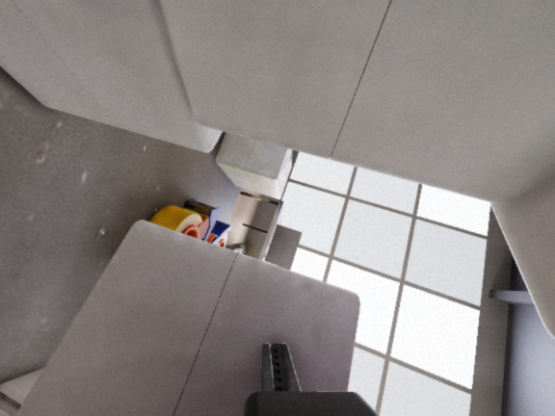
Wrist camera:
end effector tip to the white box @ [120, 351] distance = 0.082 m
